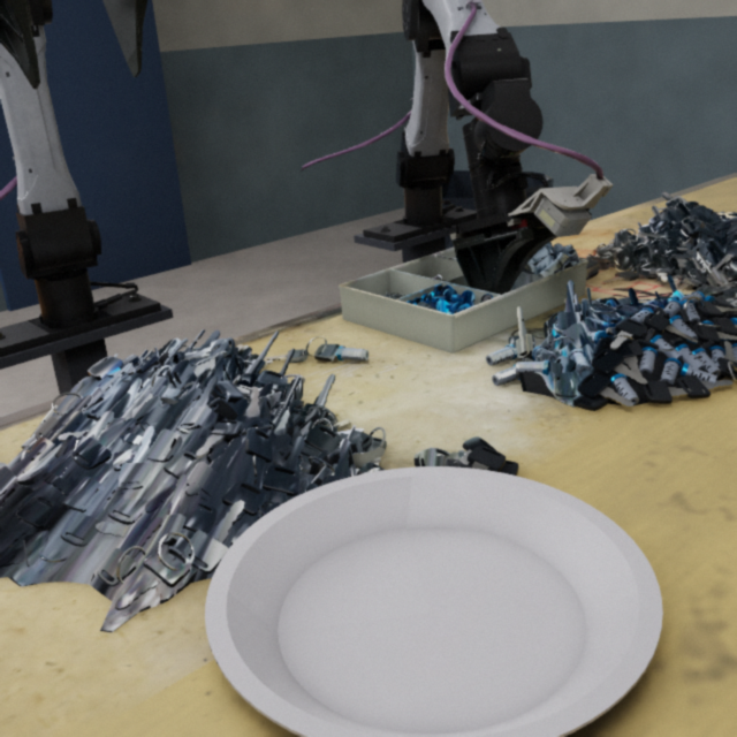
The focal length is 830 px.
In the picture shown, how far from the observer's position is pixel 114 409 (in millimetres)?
669

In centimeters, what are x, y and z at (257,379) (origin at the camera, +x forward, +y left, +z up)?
(73.2, 9.8, -1.0)

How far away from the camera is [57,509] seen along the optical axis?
59.2 cm

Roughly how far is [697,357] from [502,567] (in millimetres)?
360

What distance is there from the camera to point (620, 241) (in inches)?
45.35

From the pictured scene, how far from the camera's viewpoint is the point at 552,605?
1.629ft

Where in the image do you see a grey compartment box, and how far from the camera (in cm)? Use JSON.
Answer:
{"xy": [366, 302], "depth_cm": 95.5}

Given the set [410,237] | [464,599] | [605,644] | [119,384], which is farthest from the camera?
[410,237]

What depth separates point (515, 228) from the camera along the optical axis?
88.0 centimetres

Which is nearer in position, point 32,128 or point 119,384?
point 119,384

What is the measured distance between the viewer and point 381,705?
1.418 ft

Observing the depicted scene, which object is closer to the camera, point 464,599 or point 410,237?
point 464,599

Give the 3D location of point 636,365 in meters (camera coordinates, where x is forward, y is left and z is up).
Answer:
(0.766, -0.247, 0.003)

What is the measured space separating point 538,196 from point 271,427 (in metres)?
0.388

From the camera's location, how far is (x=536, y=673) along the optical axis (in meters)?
0.447

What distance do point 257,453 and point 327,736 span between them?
0.258m

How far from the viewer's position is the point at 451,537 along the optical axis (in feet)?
1.860

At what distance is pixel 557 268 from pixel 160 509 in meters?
0.582
